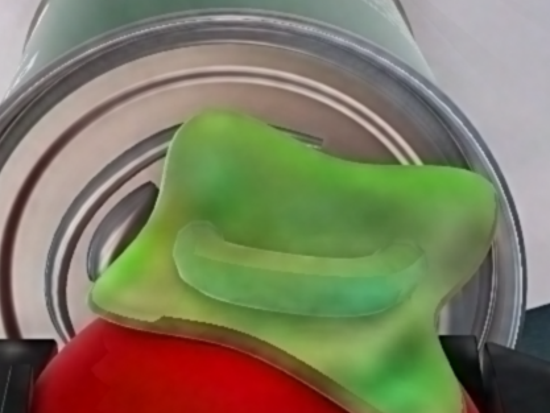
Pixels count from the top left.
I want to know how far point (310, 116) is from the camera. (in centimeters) approximately 15.6 cm
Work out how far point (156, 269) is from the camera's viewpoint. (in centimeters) approximately 11.7 cm
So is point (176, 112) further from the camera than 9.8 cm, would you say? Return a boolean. true
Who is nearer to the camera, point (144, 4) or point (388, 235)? point (388, 235)
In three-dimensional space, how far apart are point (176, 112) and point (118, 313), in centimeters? approximately 4.5 cm
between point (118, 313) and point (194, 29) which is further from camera point (194, 29)
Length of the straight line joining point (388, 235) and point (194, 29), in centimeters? approximately 4.4 cm
